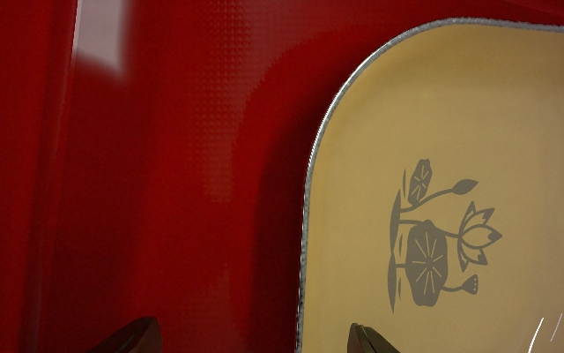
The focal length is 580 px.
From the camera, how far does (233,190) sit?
0.587 ft

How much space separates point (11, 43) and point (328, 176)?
10.6 cm

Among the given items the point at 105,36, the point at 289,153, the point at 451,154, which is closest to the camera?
the point at 105,36

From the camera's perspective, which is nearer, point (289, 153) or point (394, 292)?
point (289, 153)

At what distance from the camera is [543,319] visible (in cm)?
23.0

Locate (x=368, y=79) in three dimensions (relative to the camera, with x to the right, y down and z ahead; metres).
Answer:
(0.027, -0.030, 0.177)

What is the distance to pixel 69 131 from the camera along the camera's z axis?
159 millimetres

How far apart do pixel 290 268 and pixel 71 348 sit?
0.071m

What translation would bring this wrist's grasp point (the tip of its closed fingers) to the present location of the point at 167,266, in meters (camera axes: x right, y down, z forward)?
(-0.028, -0.004, 0.041)

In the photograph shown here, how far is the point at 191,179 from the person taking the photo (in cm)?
17.4

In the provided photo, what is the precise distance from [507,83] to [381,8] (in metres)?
0.053

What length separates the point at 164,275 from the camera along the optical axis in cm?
17.6

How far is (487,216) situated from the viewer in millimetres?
215

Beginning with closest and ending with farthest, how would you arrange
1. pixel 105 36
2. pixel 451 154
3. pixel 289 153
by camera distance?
pixel 105 36, pixel 289 153, pixel 451 154

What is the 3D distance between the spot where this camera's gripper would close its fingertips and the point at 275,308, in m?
0.058

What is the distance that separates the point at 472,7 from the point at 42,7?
13.9 cm

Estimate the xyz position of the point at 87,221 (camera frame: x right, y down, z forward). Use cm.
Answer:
(-5.5, 1.3, 16.5)

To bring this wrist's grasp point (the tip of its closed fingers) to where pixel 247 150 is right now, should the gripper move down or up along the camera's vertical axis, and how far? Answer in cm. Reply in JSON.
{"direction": "up", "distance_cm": 3.9}

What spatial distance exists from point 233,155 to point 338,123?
0.035 m

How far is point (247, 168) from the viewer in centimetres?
17.9

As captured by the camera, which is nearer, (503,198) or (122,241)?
(122,241)

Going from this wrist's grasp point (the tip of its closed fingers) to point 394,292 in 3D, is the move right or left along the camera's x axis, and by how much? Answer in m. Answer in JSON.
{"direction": "right", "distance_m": 0.046}

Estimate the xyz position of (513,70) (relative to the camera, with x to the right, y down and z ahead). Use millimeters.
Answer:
(78, -36, 195)

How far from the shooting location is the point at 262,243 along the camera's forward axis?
185mm

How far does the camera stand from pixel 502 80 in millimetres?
199

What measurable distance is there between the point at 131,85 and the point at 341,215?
0.259 ft

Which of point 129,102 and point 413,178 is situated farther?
point 413,178
